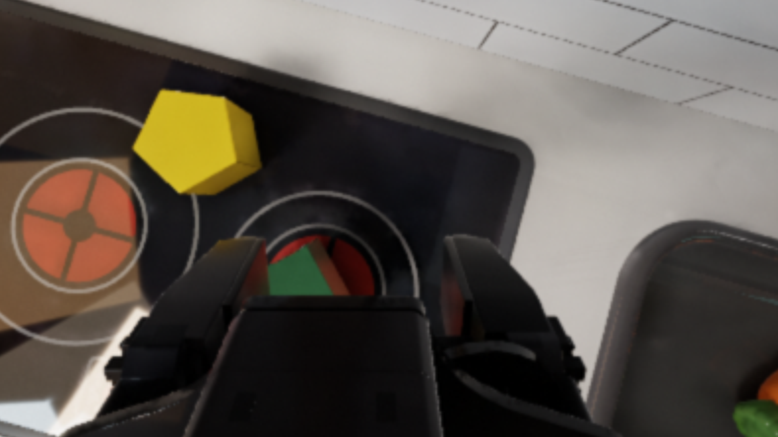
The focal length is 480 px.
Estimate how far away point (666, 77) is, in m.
0.201
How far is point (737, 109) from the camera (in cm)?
21.3
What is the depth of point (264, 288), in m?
0.134
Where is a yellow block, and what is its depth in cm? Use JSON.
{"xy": [221, 156], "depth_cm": 17.9}
